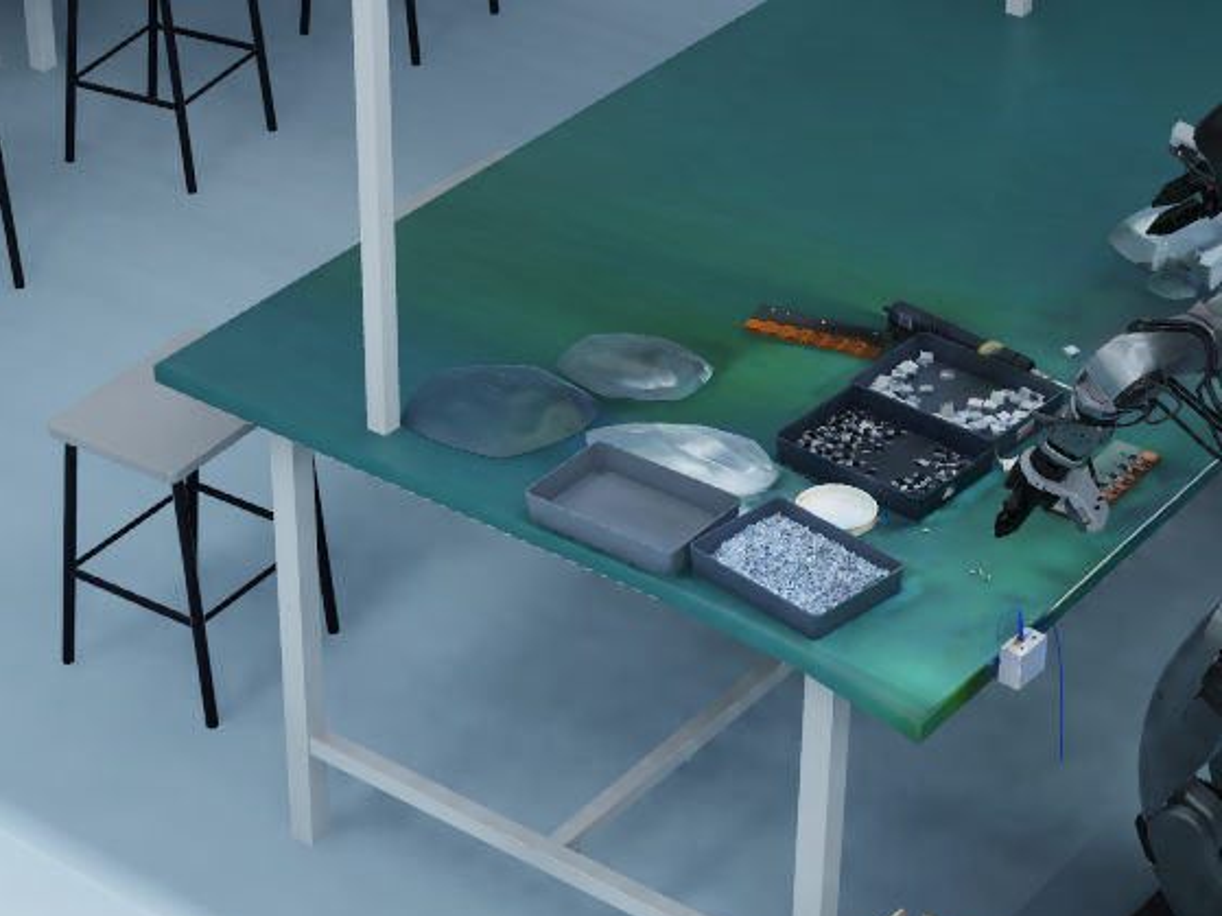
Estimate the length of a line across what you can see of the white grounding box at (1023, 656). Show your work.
Real span ≈ 7.2 cm
Edge pixels: (999, 681), (1044, 636)
Apparent span = sqrt((1044 - 999)^2 + (681 - 636)^2) = 64 px
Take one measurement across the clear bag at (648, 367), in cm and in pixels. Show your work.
Real span ≈ 20.0 cm
Edge pixels: (557, 362), (712, 372)
Apparent span = sqrt((712 - 557)^2 + (372 - 362)^2) = 155 px
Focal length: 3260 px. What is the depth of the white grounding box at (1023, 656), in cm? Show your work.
Distance = focal length * real span / apparent span = 3260 * 7.2 / 64 = 366.8 cm
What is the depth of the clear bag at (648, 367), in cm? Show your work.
Distance = focal length * real span / apparent span = 3260 * 20.0 / 155 = 420.6 cm
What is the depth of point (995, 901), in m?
4.429
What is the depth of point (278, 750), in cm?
475.5
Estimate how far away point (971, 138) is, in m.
4.727
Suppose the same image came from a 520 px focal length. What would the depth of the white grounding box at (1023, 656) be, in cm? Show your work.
Distance = focal length * real span / apparent span = 520 * 7.2 / 64 = 58.5 cm
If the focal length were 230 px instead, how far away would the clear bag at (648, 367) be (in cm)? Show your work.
Distance = focal length * real span / apparent span = 230 * 20.0 / 155 = 29.7 cm
